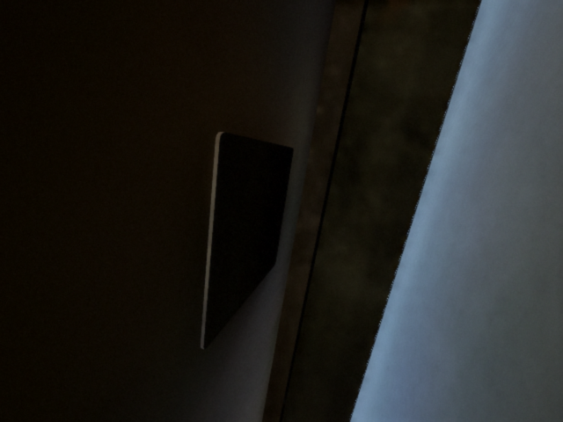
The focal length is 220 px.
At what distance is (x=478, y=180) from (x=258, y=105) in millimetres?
159

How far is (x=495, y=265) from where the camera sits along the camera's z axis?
4.77 inches

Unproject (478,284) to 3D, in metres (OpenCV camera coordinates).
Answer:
(0.116, 0.043, 0.132)

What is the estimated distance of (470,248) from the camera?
0.487 ft

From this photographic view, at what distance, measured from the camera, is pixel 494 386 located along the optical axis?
0.340 ft

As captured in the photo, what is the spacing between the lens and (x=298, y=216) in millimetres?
291

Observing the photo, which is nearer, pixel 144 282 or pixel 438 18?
pixel 144 282

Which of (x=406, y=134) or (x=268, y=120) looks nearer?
(x=268, y=120)

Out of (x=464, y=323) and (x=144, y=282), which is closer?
(x=144, y=282)

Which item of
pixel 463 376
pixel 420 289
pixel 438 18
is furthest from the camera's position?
pixel 438 18

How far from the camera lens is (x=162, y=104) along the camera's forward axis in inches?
2.63

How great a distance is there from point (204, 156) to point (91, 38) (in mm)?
46

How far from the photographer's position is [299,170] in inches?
9.58

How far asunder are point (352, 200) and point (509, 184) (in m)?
0.18

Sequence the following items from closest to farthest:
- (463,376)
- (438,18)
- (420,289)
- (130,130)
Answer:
1. (130,130)
2. (463,376)
3. (420,289)
4. (438,18)

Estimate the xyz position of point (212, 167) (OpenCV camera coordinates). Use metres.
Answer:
(-0.030, -0.019, 0.096)

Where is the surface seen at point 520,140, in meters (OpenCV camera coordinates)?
(0.133, -0.039, 0.125)

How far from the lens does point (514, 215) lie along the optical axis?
0.381 ft

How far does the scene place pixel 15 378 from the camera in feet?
0.16

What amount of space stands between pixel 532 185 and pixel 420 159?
176 mm

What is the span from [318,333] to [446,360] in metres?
0.24

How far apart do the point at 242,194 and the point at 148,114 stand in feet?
0.21

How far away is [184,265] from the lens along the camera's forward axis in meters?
0.09
